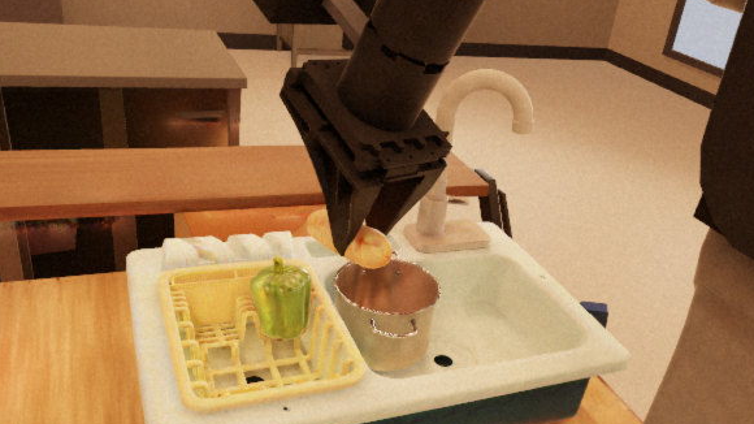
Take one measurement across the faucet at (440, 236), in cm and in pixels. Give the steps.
Real size ≈ 8.8 cm
Opposite edges: (406, 239), (487, 233)
Size in pixels = √((487 - 406)² + (239 - 233)²) = 81 px
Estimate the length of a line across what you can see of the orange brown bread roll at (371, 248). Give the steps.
Real size ≈ 2.9 cm
Opposite edges: (353, 240), (390, 258)
Size in pixels = √((390 - 353)² + (258 - 240)²) = 41 px
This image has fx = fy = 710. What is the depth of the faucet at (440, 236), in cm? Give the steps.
Distance = focal length · real size / size in pixels = 710 · 8.8 / 81 = 77.1 cm
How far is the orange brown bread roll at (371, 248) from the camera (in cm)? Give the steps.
Distance = focal length · real size / size in pixels = 710 · 2.9 / 41 = 50.2 cm
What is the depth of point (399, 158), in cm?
45.7
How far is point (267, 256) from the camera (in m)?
0.657
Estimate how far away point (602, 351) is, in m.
0.603
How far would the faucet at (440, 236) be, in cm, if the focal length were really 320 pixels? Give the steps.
Distance = focal length · real size / size in pixels = 320 · 8.8 / 81 = 34.8 cm
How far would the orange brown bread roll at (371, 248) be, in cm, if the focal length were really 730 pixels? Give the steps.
Distance = focal length · real size / size in pixels = 730 · 2.9 / 41 = 51.6 cm
